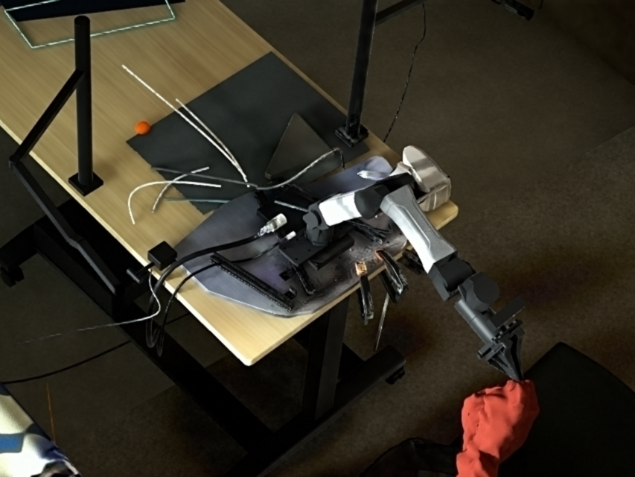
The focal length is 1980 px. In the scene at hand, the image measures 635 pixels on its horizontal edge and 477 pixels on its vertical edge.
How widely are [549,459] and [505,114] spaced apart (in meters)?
1.575

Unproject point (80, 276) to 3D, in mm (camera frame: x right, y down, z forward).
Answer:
(-624, 99, 5209)

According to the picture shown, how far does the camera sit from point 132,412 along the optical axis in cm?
514.8

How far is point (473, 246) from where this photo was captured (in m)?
5.574

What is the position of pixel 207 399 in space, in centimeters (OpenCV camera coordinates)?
(-28.2, 41.0, 506.5)

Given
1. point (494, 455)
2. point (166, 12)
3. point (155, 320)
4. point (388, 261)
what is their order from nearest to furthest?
point (494, 455) → point (388, 261) → point (166, 12) → point (155, 320)

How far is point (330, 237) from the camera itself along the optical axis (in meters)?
4.534

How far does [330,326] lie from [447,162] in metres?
1.180

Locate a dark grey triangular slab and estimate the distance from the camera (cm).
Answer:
(301, 137), 475.7 cm

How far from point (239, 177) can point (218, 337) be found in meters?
0.449

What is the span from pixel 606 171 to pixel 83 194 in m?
1.821

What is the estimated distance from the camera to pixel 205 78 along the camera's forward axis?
4.875 metres

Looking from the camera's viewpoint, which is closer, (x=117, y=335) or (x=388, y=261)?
(x=388, y=261)

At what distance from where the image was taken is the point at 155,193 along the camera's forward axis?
15.238ft

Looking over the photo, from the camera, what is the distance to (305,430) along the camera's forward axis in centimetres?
502.6

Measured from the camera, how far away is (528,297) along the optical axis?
17.976 ft

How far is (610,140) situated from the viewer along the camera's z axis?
5.861m

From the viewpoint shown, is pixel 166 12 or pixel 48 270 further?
pixel 48 270
